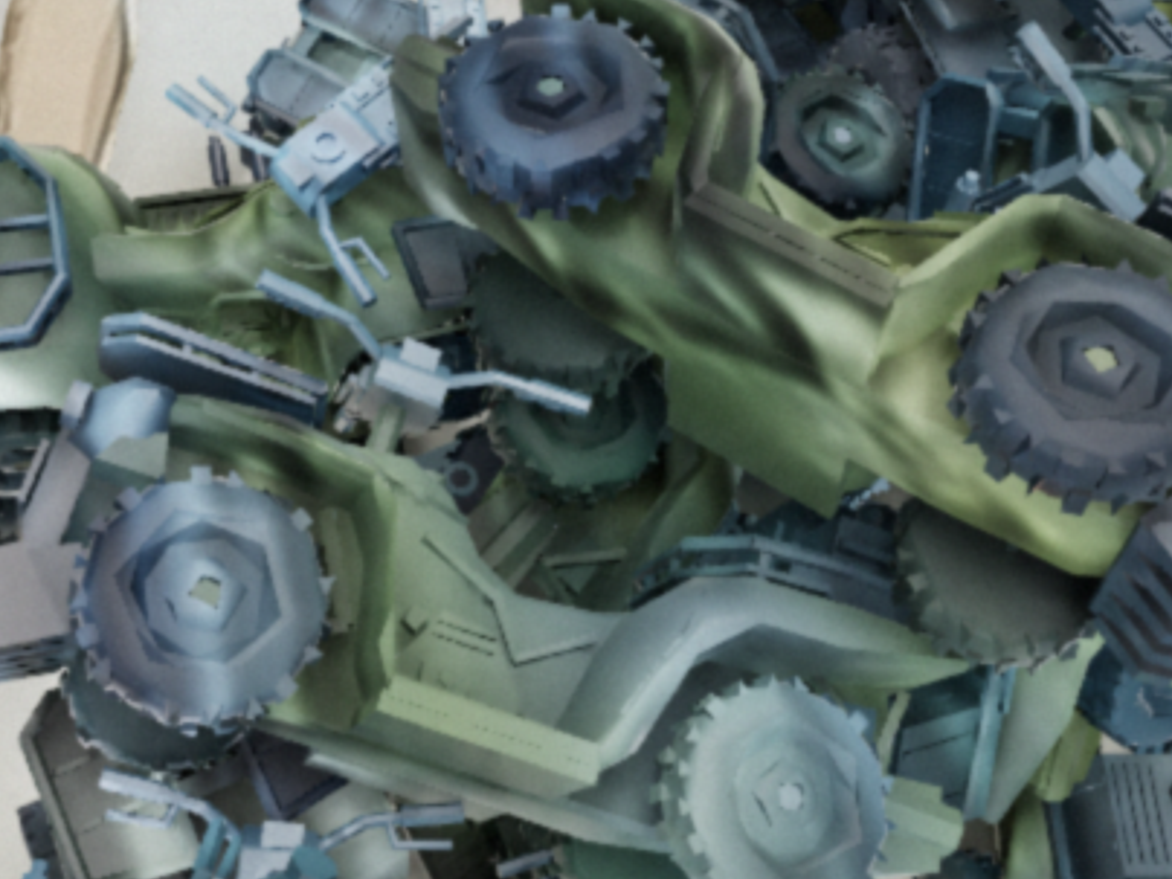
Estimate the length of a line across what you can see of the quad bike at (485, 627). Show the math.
True size ≈ 19.9 cm
Edges: (35, 456), (959, 809)
Size in the image = √((959 − 35)² + (809 − 456)²) = 989 px
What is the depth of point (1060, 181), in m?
0.304
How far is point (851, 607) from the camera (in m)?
0.300
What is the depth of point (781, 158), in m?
0.389
